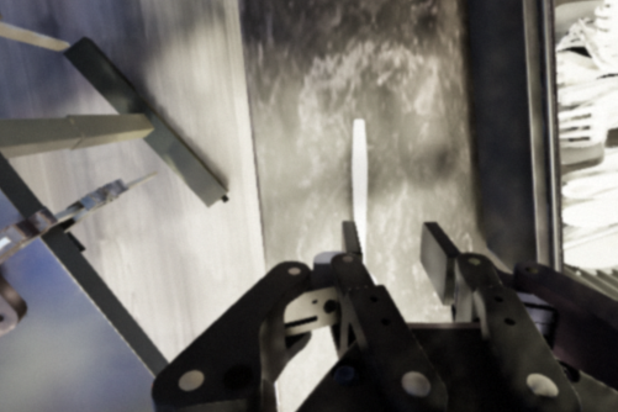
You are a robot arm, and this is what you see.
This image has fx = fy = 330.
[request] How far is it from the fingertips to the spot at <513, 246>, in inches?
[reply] 4.1 in
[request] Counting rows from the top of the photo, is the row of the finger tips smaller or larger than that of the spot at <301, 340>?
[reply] smaller
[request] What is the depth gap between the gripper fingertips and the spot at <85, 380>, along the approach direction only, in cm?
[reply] 9.3 cm
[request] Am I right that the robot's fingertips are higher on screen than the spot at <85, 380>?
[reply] yes
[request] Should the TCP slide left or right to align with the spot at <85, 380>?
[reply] left
